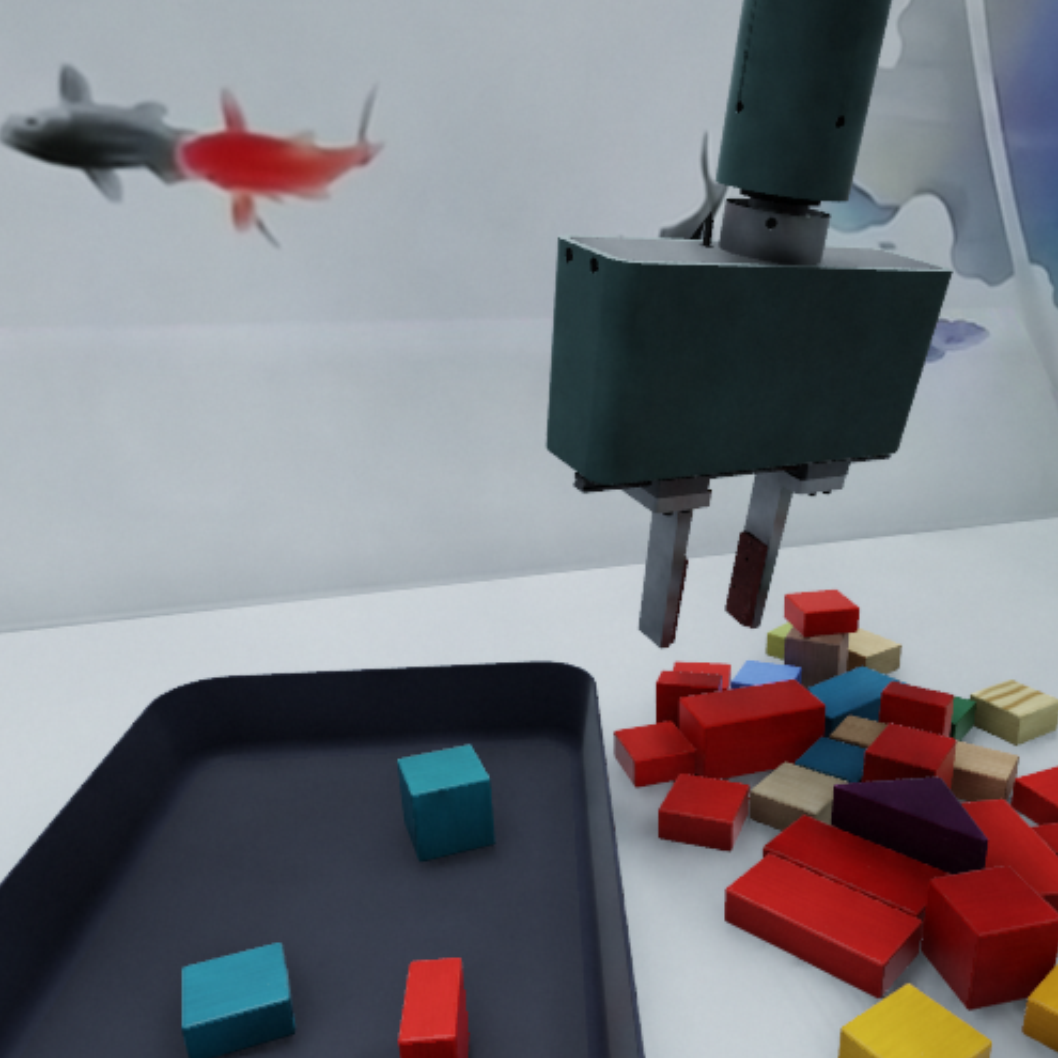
Comparing the red rectangular block at (819, 915) and the red block at (646, 764), the more distant object is the red block.
Measured along its longest side, the red rectangular block at (819, 915) is about 6.1 cm.
By my estimate, the teal square block at (251, 1018) is 28.1 cm from the camera.
